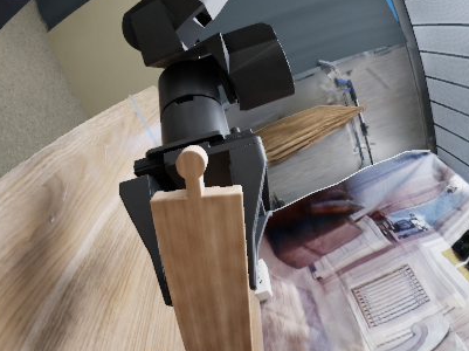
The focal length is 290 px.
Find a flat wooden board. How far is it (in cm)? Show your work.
Location: (207, 290)
Edges: (165, 274), (247, 268)
Span in pixels = √((247 - 165)² + (274 - 268)²) = 82 px
Actual span ≈ 3.9 cm
Depth = focal length · actual span / span in pixels = 290 · 3.9 / 82 = 13.8 cm
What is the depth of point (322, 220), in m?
1.106
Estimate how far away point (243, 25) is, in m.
1.628
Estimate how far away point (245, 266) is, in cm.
12.9
